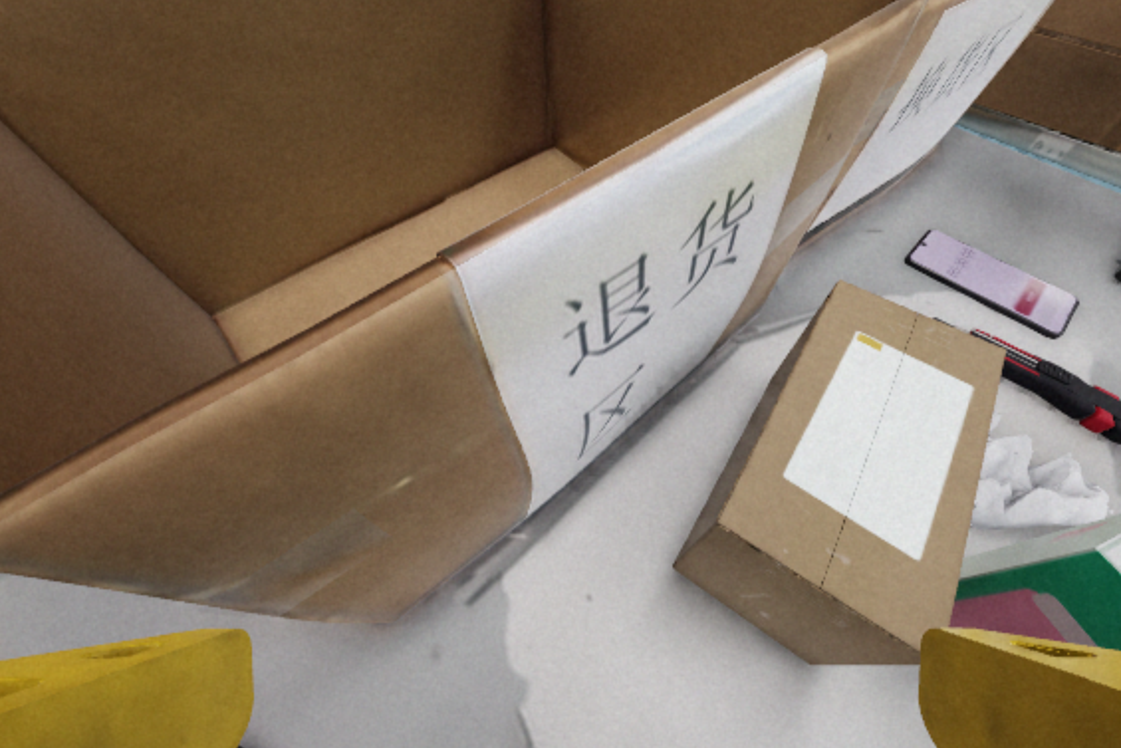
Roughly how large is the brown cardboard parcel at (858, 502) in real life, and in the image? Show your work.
Real size ≈ 24.2 cm
Opposite edges: (783, 646), (952, 327)
Size in pixels = √((952 - 783)² + (646 - 327)²) = 361 px
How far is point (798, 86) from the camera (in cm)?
21.7
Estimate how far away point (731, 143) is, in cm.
20.5
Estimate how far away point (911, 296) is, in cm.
51.9
